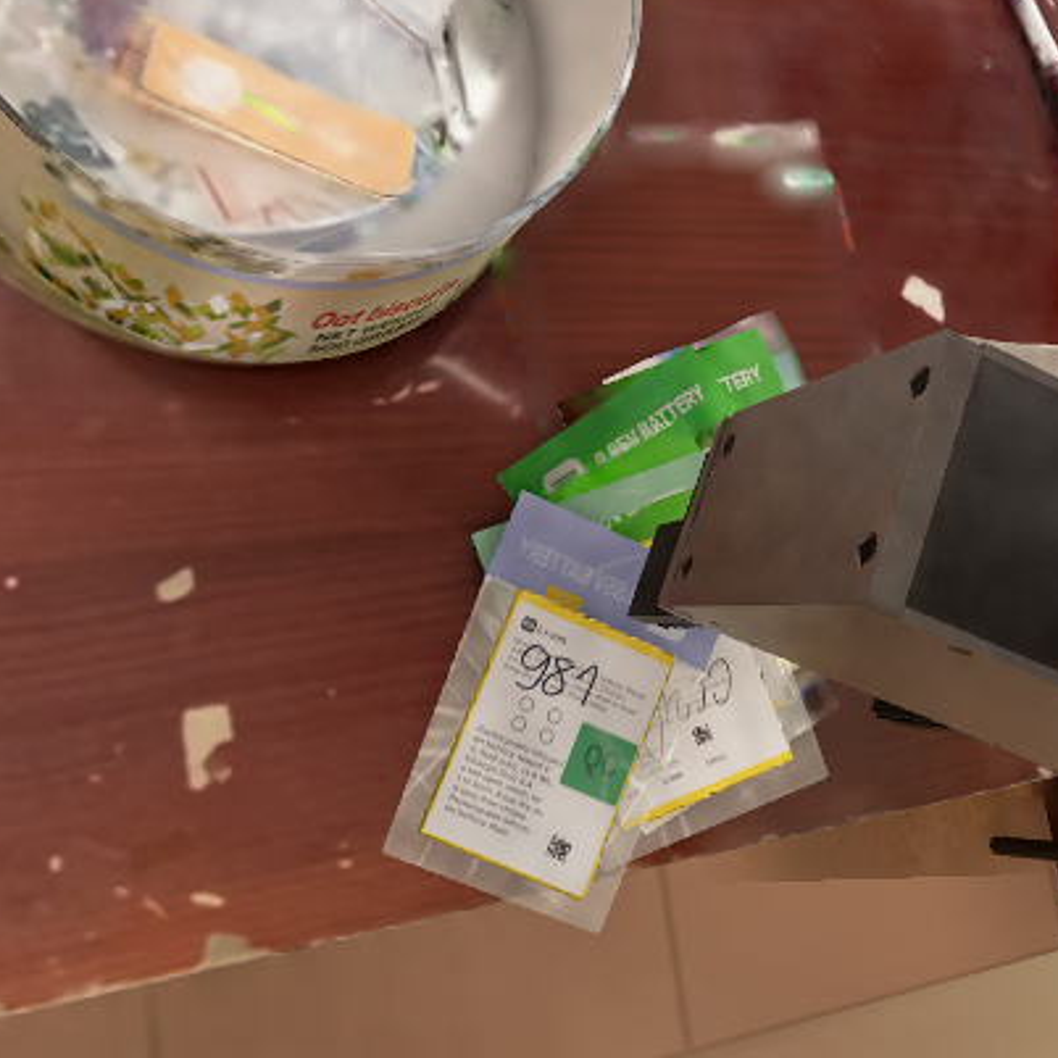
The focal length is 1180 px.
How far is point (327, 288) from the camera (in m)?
0.323
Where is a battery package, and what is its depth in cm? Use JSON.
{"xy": [606, 714], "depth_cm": 38.0}
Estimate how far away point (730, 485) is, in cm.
23.2
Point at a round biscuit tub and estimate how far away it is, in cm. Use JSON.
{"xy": [14, 180], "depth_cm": 31.5}
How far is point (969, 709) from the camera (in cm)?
22.4
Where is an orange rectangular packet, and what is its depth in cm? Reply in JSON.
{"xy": [346, 122], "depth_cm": 37.7}
